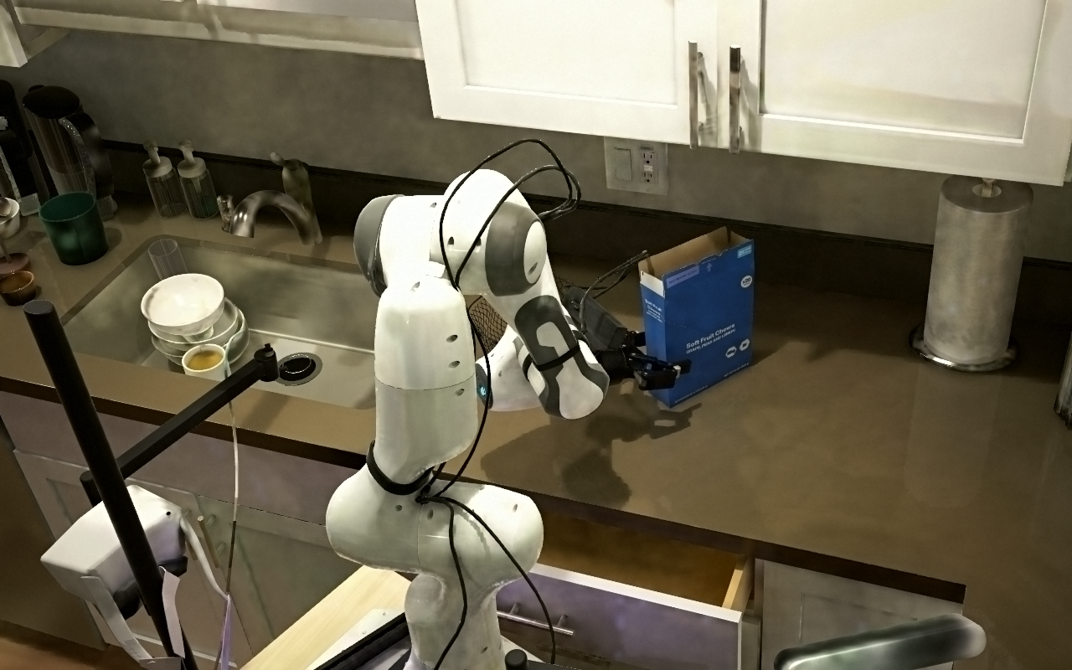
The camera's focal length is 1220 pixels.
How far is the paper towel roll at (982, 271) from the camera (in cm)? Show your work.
Real size ≈ 13.0 cm
Opposite edges: (931, 266), (1019, 276)
Size in pixels = √((1019 − 931)² + (276 − 266)²) = 89 px
Depth = focal length × real size ÷ size in pixels = 1220 × 13.0 ÷ 89 = 178.2 cm
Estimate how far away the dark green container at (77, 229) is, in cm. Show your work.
Real size ≈ 15.3 cm
Opposite edges: (63, 193), (83, 264)
Size in pixels = √((83 − 63)² + (264 − 193)²) = 74 px
Depth = focal length × real size ÷ size in pixels = 1220 × 15.3 ÷ 74 = 252.2 cm
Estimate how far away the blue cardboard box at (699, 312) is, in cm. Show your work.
Real size ≈ 25.4 cm
Opposite edges: (694, 238), (706, 389)
Size in pixels = √((706 − 694)² + (389 − 238)²) = 151 px
Depth = focal length × real size ÷ size in pixels = 1220 × 25.4 ÷ 151 = 205.2 cm
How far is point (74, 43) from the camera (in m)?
2.51
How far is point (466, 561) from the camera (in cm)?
134.1
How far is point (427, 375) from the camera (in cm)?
127.9
